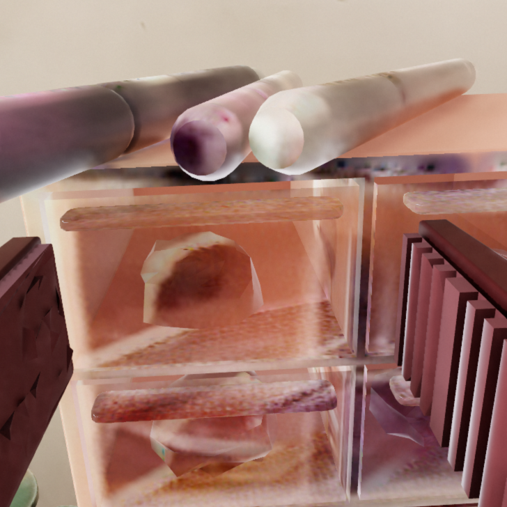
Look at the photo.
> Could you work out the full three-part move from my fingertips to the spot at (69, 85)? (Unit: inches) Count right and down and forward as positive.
-5, +0, +16
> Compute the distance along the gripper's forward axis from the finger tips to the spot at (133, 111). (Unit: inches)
1
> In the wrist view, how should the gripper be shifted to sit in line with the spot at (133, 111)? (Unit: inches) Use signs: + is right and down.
-1, -1
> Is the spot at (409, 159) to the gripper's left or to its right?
right
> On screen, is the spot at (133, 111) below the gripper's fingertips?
No
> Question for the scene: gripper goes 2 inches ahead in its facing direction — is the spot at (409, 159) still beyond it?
No
